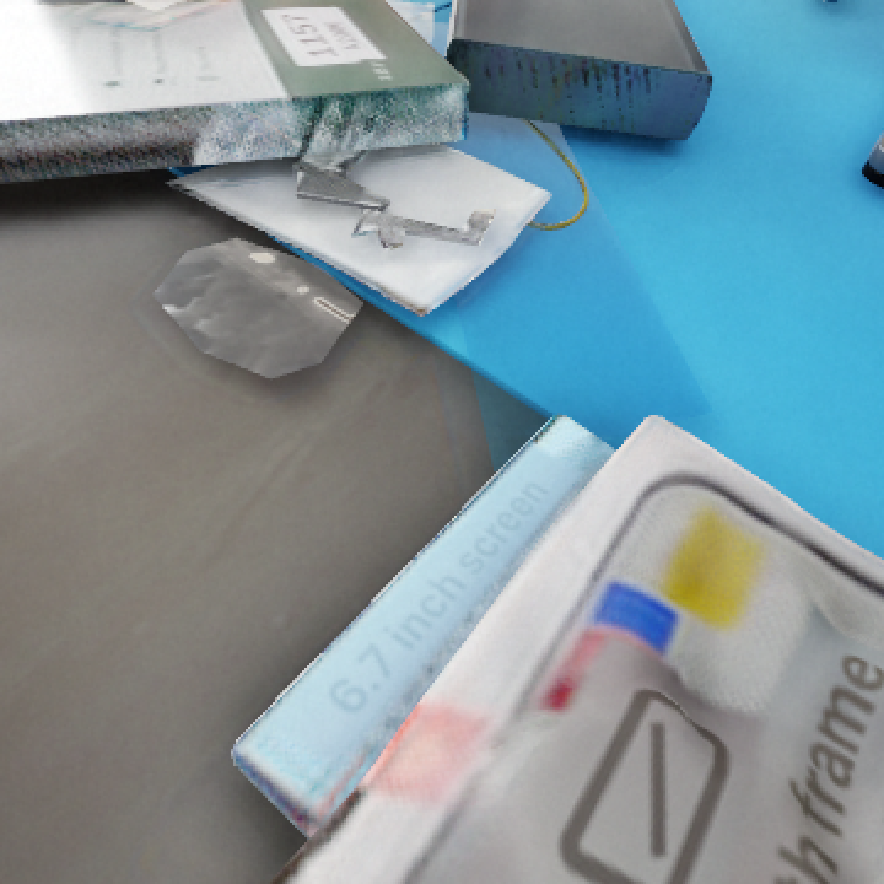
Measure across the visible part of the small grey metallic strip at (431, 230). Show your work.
Actual size: about 3.3 cm
Edges: (353, 230), (485, 230)
Size in the image = 485 - 353 = 132 px
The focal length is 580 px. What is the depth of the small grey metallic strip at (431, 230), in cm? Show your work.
Depth = focal length * actual size / size in the image = 580 * 3.3 / 132 = 14.5 cm
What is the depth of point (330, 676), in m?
0.079
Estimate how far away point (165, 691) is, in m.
0.090
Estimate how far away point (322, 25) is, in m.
0.179
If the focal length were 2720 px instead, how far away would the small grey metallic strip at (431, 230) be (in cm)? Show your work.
Depth = focal length * actual size / size in the image = 2720 * 3.3 / 132 = 68.0 cm
